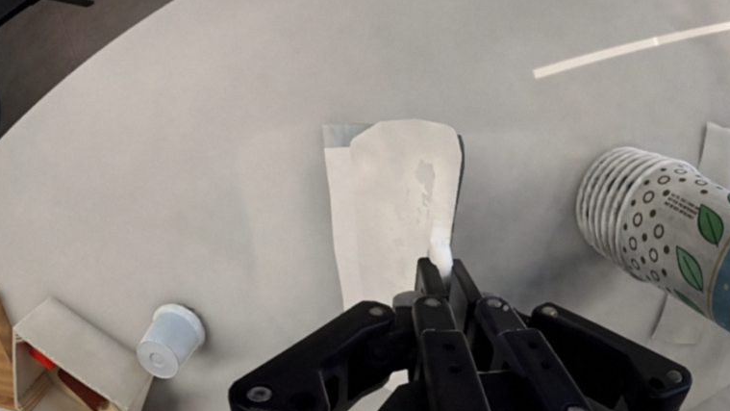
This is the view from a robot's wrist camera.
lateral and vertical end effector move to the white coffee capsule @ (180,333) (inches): 6.8 to the left, then 3.7 down
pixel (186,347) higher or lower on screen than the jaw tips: lower
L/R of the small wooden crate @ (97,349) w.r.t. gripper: left
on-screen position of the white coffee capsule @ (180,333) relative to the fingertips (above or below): below
